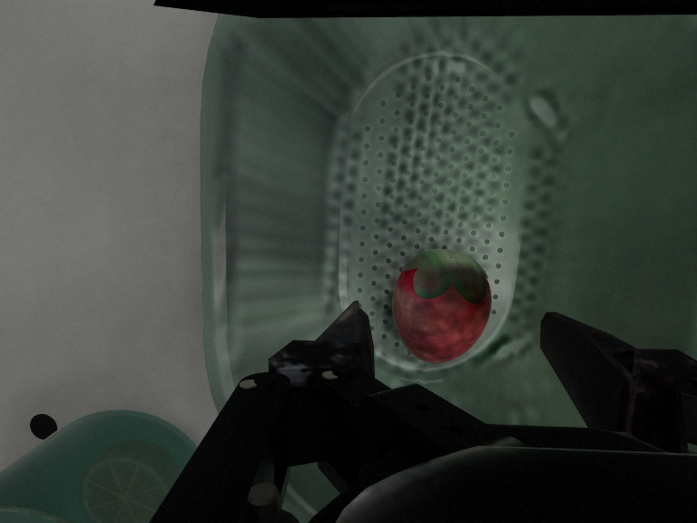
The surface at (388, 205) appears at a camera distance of 24.2 centimetres.
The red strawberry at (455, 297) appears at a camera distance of 20.0 centimetres.
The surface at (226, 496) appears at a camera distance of 6.6 centimetres.
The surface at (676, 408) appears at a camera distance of 9.8 centimetres.
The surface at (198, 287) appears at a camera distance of 25.7 centimetres.
